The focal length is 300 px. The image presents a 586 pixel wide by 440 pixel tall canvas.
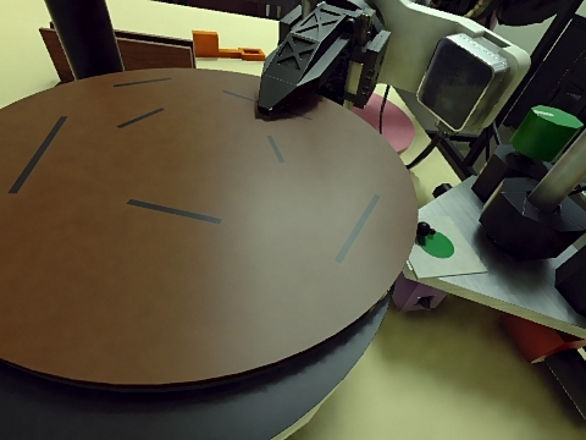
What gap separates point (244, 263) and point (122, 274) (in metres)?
0.027

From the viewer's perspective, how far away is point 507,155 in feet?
0.484

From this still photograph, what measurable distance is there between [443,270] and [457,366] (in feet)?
0.168

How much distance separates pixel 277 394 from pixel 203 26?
0.487 m

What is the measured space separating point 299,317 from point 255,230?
0.091 feet

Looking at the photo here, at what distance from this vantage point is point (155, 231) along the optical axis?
0.261 ft

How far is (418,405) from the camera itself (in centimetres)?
12.1

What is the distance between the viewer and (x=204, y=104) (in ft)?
0.421

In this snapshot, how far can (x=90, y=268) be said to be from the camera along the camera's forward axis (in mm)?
70

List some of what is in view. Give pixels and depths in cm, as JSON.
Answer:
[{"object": "disc", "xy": [142, 256], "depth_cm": 7.4}]

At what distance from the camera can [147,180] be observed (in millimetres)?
92

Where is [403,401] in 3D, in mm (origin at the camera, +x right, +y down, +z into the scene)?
(47, 76, 122)

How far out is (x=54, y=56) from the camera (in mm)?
245

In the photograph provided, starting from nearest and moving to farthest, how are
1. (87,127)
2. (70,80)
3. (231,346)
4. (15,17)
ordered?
1. (231,346)
2. (87,127)
3. (70,80)
4. (15,17)

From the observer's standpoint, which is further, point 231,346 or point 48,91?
point 48,91

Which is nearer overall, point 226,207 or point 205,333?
point 205,333

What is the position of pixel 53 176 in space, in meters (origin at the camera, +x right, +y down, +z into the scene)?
(-0.067, -0.012, 0.089)

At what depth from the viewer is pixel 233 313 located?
6.6 cm
